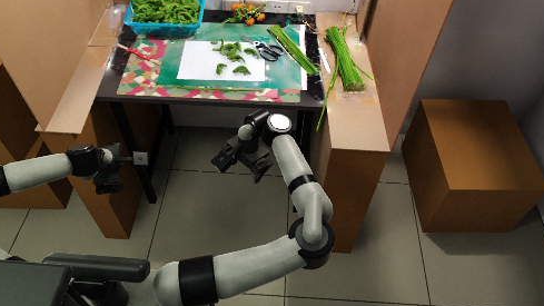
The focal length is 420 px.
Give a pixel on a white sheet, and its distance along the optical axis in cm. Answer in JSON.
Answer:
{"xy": [200, 60], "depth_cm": 151.1}

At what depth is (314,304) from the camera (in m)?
1.721

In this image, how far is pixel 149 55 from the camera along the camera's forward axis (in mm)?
1525

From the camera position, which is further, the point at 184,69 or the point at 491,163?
the point at 491,163

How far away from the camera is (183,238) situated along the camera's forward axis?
1888mm

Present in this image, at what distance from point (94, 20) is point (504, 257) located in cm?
197.4

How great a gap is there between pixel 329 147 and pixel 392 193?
0.863 m

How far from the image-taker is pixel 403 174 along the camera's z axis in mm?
2131

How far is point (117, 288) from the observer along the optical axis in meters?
0.753

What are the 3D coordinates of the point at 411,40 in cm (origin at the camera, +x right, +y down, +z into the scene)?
(36.8, -29.8, 111.0)

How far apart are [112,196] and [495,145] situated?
160.2 centimetres

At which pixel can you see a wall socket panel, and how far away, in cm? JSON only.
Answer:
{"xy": [257, 2], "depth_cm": 168.0}

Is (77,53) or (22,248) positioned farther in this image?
(22,248)

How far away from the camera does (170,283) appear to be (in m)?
0.734

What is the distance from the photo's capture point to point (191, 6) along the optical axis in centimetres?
160.7

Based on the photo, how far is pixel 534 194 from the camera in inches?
66.15

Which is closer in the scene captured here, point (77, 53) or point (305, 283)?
point (77, 53)

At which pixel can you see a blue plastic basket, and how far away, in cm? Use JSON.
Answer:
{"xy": [177, 29], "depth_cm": 156.5}

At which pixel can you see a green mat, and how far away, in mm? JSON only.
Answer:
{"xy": [286, 67], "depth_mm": 1499}

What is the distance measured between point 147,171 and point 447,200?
1.297 m

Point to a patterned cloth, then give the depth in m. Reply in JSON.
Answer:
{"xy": [137, 80], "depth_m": 1.441}

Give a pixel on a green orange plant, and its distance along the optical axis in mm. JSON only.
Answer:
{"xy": [237, 13], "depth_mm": 1647}

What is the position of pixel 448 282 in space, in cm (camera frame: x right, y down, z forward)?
(75.3, 54.9, 178.9)
